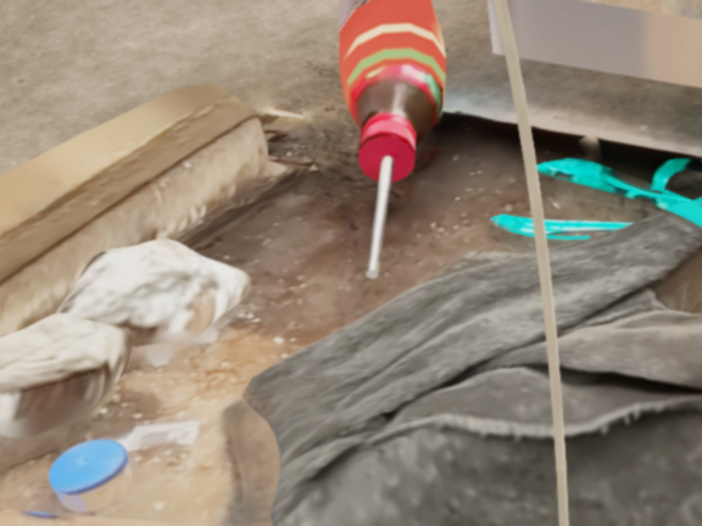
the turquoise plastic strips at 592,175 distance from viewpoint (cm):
67
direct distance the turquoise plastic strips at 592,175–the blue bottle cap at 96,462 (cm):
27
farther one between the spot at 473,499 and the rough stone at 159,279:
rough stone at 159,279
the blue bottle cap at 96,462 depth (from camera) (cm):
56
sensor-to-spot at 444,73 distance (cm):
73
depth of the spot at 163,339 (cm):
62
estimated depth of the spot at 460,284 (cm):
59
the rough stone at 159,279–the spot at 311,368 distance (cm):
9
